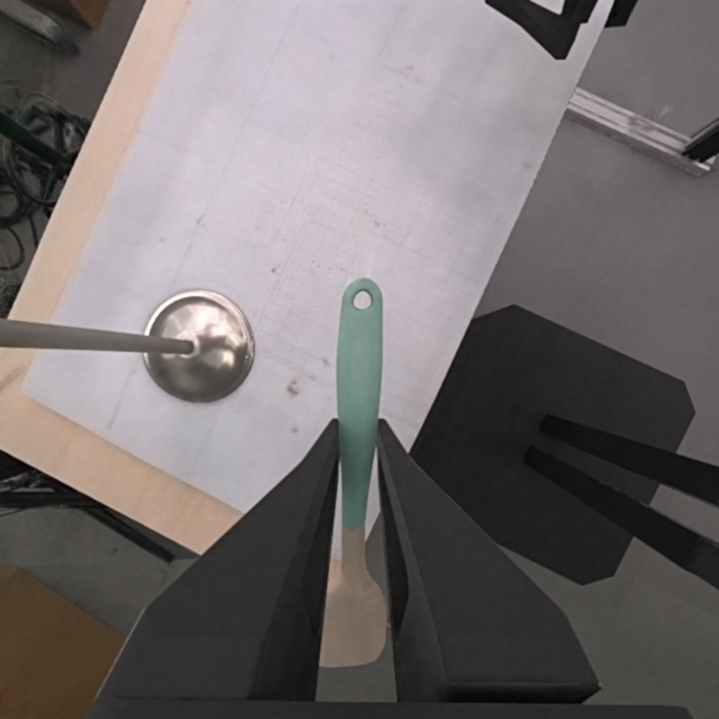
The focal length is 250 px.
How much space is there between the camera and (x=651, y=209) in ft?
2.98

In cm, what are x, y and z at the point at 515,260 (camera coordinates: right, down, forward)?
(57.1, -36.2, 93.0)

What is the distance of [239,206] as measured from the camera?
0.34 meters

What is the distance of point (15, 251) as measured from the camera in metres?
1.00

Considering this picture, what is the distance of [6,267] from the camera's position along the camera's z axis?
1001mm

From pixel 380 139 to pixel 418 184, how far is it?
7.8 cm

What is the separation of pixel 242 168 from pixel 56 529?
1507 millimetres

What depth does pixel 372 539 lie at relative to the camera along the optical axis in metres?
0.93

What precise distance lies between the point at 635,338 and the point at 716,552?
86.6cm

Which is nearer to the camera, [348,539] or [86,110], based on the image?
[348,539]

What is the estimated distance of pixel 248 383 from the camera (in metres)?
0.33

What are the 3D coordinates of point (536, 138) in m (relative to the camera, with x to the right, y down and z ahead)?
(0.224, -0.279, 0.320)

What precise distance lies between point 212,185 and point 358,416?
0.40m

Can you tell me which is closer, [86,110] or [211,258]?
[211,258]

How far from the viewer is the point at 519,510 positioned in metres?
0.68

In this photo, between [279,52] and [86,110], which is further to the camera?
[86,110]

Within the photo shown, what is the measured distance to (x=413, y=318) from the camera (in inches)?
12.90
